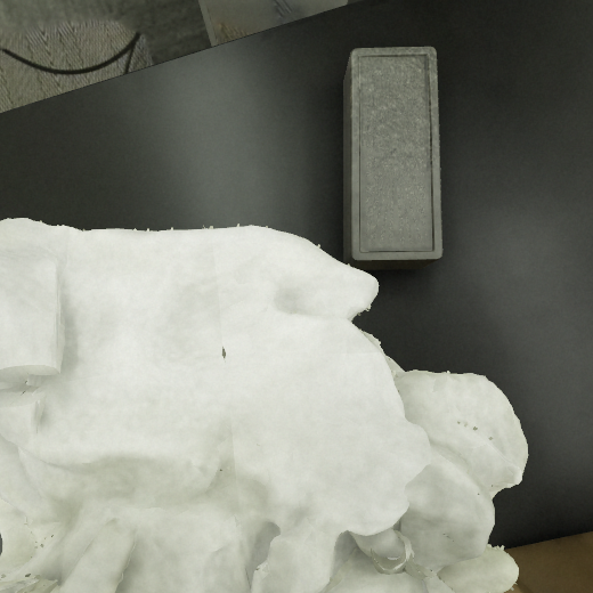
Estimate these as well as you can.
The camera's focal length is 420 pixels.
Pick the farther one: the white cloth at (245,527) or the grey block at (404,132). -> That's the grey block.
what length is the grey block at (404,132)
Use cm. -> That's around 12.8cm.
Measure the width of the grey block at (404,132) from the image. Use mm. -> It's about 54mm across.
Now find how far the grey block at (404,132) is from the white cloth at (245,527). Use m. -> Roughly 0.228m.
